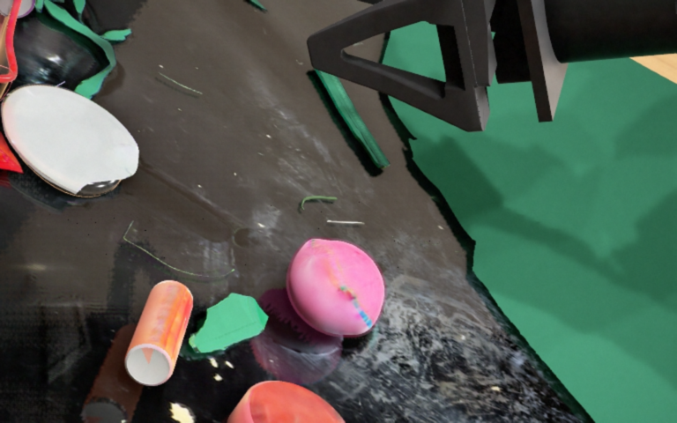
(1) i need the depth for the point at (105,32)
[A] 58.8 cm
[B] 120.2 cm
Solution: B
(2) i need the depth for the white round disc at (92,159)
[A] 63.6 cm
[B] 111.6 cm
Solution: B
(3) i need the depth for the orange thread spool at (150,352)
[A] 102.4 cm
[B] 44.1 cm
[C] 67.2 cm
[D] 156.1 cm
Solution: A
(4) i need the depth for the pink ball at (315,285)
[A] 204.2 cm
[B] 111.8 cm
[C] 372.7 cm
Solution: B
